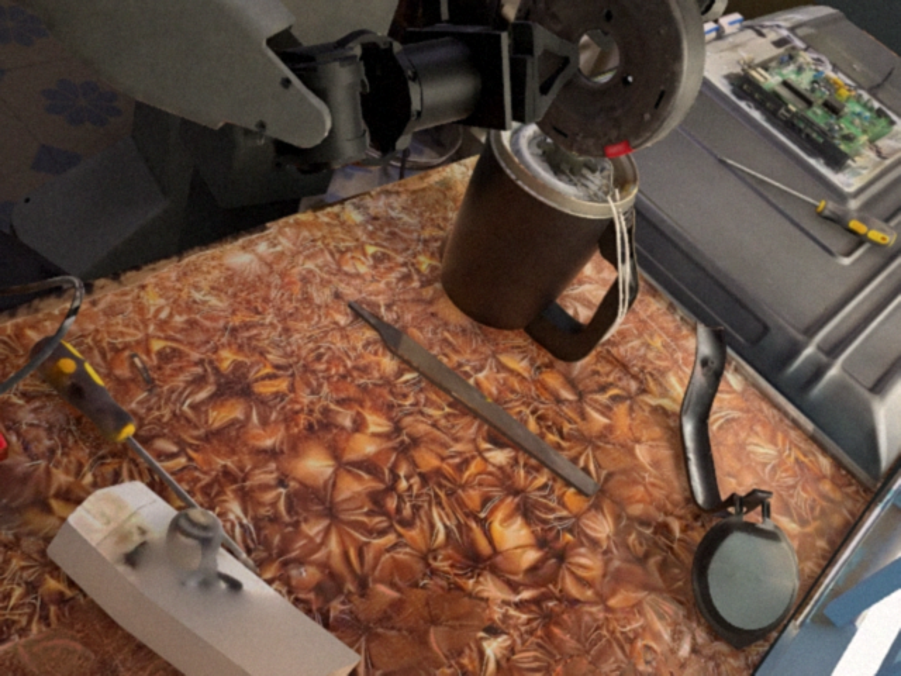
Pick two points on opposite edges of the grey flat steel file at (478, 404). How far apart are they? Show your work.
Real size ≈ 29.5 cm
Opposite edges: (347, 304), (593, 493)
Size in pixels = √((593 − 347)² + (493 − 304)²) = 310 px
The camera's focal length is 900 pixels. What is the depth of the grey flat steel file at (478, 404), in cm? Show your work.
Depth = focal length × real size / size in pixels = 900 × 29.5 / 310 = 85.6 cm
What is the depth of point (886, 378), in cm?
103.7
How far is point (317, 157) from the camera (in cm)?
56.1
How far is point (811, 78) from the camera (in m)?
1.46
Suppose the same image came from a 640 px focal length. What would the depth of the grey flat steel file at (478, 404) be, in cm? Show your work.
Depth = focal length × real size / size in pixels = 640 × 29.5 / 310 = 60.9 cm
